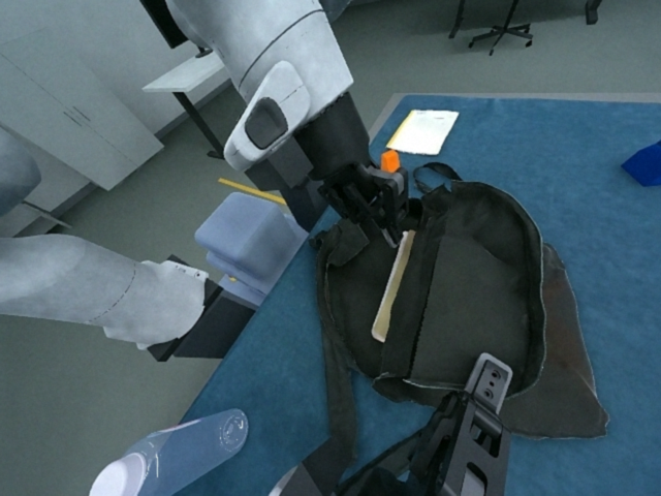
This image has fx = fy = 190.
(1) The white booklet seen at (418, 127) is how far from the camera?
Solution: around 23.3 inches
(2) The surface at (93, 292) is how far from the camera?
Solution: around 10.7 inches
(3) The surface at (496, 301) is how far from the camera?
Solution: around 7.8 inches
(4) The clear water bottle seen at (221, 434) is how far from the camera?
Solution: around 10.0 inches
(5) The surface at (199, 344) is how far from the camera?
Solution: around 17.2 inches
(6) The surface at (169, 372) is how far from the camera?
Solution: around 46.0 inches
